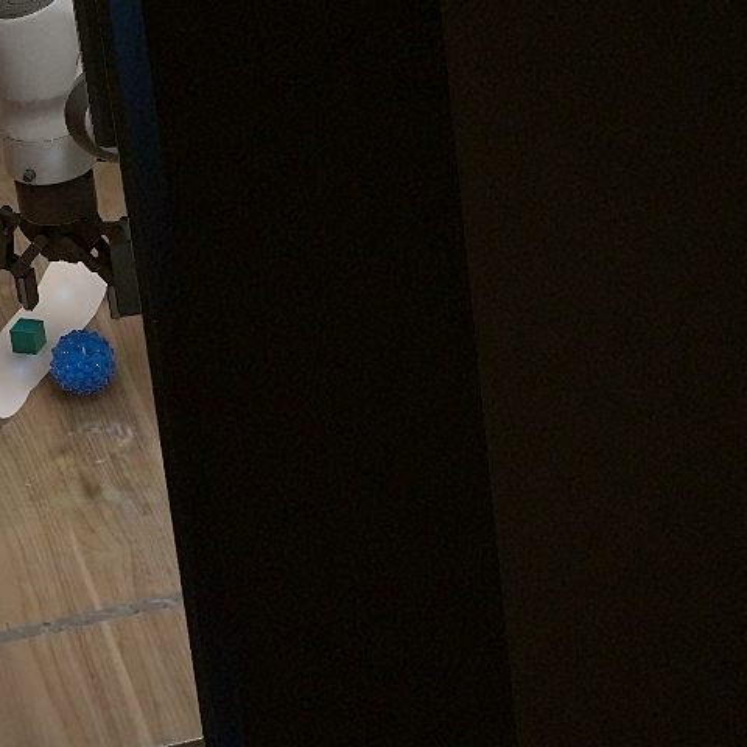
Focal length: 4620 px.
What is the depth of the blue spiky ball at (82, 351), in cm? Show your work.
Actual size ≈ 6.3 cm
Endpoints: (82, 329), (82, 394)
Apparent size = 394 − 329 = 65 px
Depth = focal length × actual size / apparent size = 4620 × 6.3 / 65 = 447.8 cm
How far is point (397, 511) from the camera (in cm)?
245.0
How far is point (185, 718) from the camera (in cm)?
396.8
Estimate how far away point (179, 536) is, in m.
2.449
